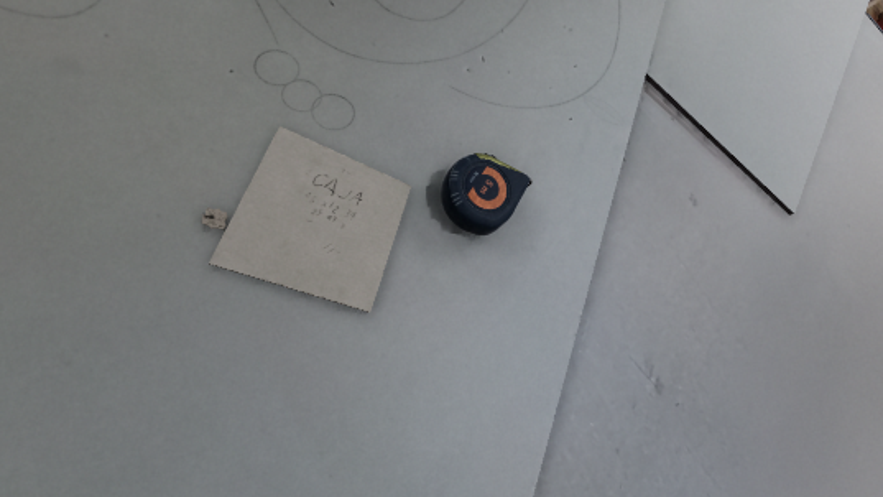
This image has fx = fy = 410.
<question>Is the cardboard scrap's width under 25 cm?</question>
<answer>Yes.</answer>
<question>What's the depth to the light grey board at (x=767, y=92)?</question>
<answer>56.0 cm.</answer>
